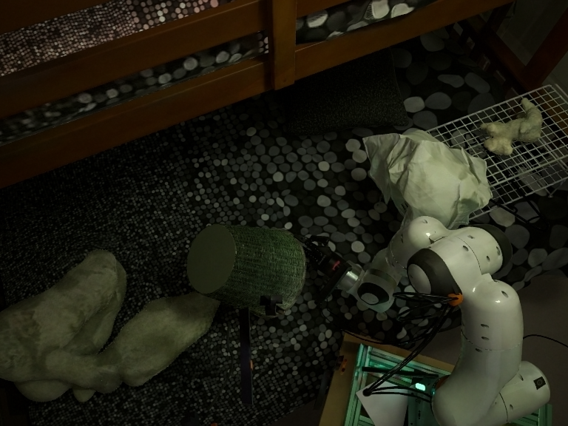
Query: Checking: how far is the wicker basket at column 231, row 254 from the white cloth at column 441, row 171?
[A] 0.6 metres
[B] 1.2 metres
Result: [A] 0.6 metres
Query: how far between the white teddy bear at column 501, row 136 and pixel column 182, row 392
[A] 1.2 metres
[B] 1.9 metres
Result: [A] 1.2 metres
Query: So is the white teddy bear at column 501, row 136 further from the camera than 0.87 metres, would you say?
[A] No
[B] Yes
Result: [B] Yes
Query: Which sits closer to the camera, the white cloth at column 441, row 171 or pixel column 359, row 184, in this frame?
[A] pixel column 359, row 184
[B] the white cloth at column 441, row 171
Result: [B] the white cloth at column 441, row 171
